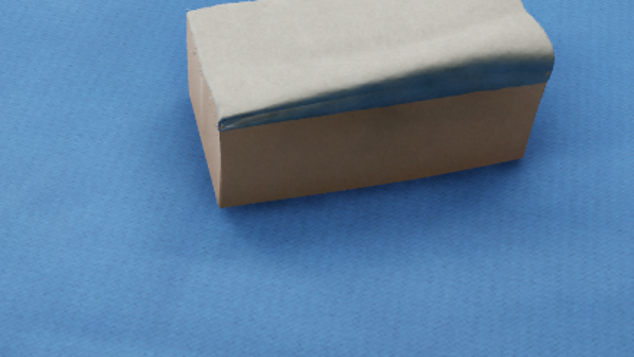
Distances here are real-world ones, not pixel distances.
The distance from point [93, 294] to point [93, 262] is 12 mm.
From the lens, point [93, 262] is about 375 mm away.
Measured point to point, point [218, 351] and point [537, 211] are 110 mm apart.
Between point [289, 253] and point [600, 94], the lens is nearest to point [289, 253].
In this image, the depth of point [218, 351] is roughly 352 mm.
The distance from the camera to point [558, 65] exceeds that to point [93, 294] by 84 mm.
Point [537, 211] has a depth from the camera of 395 mm.
